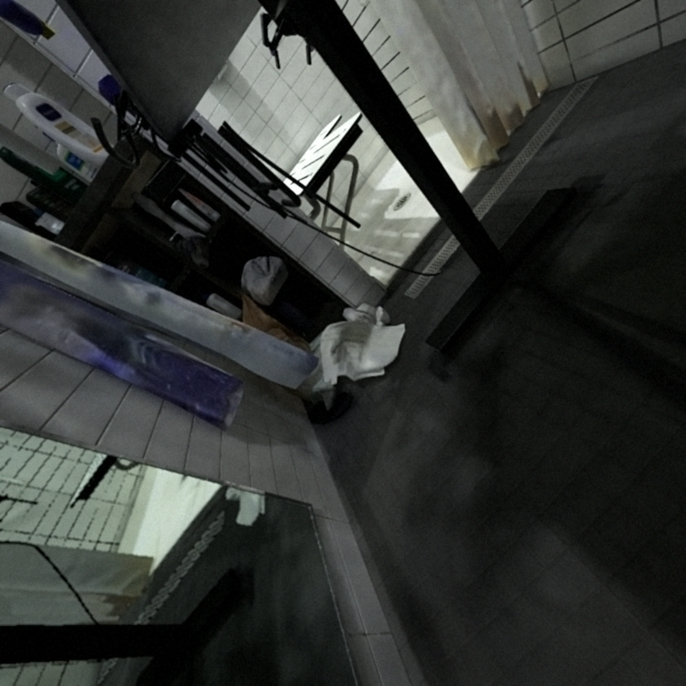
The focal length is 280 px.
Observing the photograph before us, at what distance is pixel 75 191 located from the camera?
0.86m

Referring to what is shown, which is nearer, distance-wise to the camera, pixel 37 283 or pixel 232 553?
pixel 232 553

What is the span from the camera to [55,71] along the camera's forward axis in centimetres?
79.3

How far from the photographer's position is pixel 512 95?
992 millimetres

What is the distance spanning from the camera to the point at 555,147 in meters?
0.89

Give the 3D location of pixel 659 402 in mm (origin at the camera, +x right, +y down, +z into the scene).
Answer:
(504, 95, 446)

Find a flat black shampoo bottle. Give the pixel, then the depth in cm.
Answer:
(46, 203), 83.7 cm

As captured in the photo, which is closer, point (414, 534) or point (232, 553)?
point (232, 553)

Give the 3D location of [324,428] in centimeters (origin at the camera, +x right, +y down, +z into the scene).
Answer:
(-6.7, 31.0, 101.8)

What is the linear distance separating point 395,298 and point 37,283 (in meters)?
0.98

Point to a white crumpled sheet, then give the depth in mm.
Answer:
(342, 346), 985 mm

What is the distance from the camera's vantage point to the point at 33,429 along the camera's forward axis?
408 millimetres

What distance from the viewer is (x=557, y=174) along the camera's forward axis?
0.82 meters

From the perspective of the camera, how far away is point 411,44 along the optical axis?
2.854ft

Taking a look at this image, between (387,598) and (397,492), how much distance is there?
0.663 ft

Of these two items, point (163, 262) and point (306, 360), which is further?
point (163, 262)

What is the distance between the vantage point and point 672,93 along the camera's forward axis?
2.275ft

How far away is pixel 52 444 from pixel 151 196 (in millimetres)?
888

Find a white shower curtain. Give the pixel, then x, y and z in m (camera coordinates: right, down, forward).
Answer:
(495,60), at (0.505, -0.937, 0.929)

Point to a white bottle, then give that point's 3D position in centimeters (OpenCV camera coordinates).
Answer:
(87, 150), at (-68.0, -51.2, 74.5)

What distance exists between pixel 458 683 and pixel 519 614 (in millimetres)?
153

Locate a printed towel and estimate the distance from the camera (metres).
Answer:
(46, 262), 0.554 metres

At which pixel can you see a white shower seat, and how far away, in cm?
(332, 155), 94.3 cm
